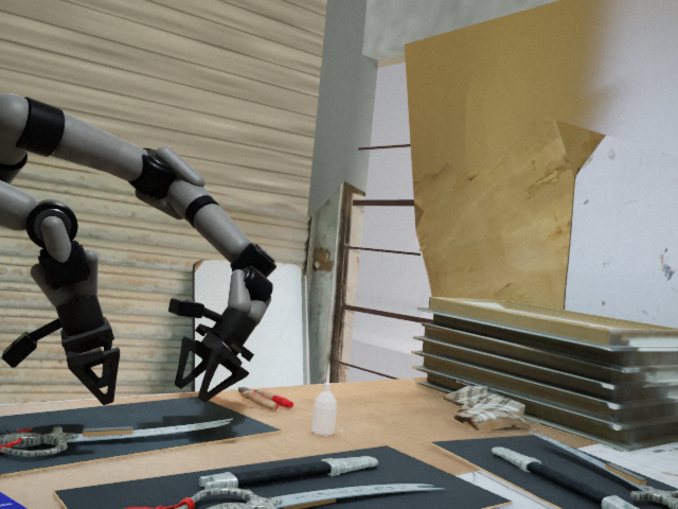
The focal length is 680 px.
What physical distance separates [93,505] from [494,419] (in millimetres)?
780

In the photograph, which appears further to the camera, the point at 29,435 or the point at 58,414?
the point at 58,414

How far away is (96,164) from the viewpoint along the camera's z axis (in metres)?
1.22

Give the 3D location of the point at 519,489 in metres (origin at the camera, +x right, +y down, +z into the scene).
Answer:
(0.257, 0.334, 0.971)

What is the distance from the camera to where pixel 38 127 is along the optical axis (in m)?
1.13

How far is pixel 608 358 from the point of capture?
1.26 m

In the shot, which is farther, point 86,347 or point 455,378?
point 455,378

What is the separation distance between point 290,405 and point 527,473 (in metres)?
0.47

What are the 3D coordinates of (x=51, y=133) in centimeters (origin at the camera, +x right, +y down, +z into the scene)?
(-48.2, -20.3, 114.4)

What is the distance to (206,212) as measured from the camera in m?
1.23

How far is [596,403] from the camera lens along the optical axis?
4.169ft

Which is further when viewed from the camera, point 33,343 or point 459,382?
point 459,382

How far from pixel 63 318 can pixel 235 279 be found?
0.918 feet

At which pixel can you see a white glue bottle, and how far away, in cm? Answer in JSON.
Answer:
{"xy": [322, 416], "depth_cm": 115.2}

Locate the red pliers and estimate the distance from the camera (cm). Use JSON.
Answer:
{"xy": [264, 396], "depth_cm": 136.0}

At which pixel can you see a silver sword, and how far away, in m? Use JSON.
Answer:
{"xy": [18, 439], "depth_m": 0.929}

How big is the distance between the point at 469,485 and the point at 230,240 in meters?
0.56

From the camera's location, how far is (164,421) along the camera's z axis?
113.4cm

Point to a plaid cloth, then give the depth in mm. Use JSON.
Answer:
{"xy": [505, 411], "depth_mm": 1334}

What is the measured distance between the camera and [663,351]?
130.0 centimetres

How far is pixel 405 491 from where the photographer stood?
0.90 metres
